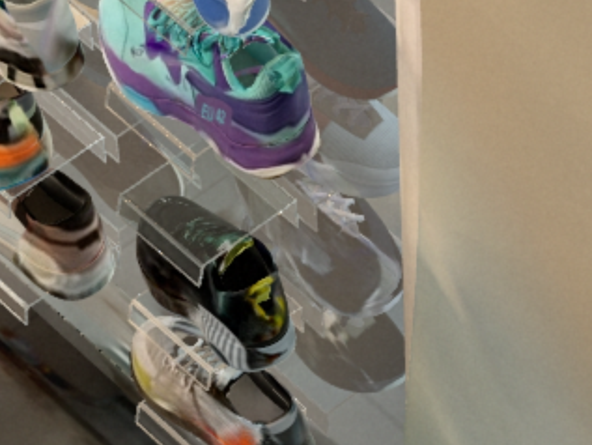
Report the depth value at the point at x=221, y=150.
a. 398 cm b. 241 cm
a. 398 cm
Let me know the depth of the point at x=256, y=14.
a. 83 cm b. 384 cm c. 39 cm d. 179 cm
b. 384 cm
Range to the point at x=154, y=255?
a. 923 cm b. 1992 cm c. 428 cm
c. 428 cm
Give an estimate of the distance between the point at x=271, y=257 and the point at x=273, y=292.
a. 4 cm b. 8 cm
a. 4 cm
